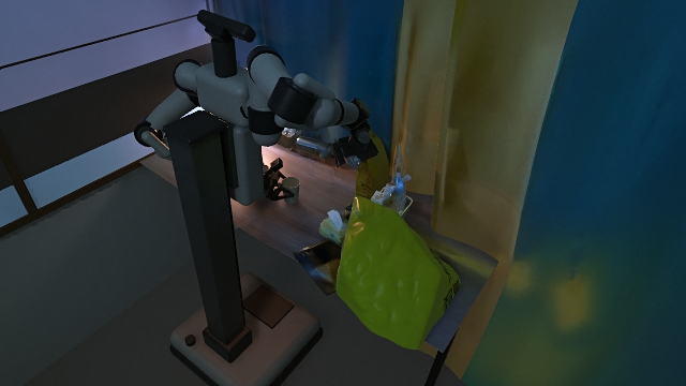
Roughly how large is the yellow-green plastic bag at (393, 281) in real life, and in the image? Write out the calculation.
Physical size: about 36.3 cm
Opposite edges: (346, 233), (435, 324)
Size in the image = sqrt((435 - 346)^2 + (324 - 233)^2) = 127 px
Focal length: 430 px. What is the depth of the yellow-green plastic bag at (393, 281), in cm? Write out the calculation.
Distance from the camera = focal length * physical size / size in the image = 430 * 36.3 / 127 = 122.9 cm
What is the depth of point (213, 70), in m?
1.160
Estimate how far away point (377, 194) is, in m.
1.497
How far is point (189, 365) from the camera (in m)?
1.792
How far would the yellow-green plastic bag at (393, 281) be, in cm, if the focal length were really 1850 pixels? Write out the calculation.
Distance from the camera = focal length * physical size / size in the image = 1850 * 36.3 / 127 = 528.8 cm
